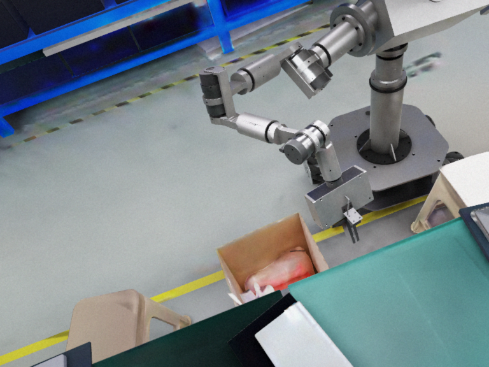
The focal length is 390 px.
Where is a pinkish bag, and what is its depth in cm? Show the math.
Position in the image: (291, 260)
Edge pixels: (245, 280), (310, 259)
Apparent size = sqrt((310 - 245)^2 + (280 - 259)^2) = 68 px
Physical size: about 30.0 cm
Depth = focal length * physical size / apparent size = 390 * 30.0 / 68 = 172.1 cm
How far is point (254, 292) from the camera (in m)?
1.70
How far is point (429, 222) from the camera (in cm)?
176.6
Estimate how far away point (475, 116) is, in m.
2.24
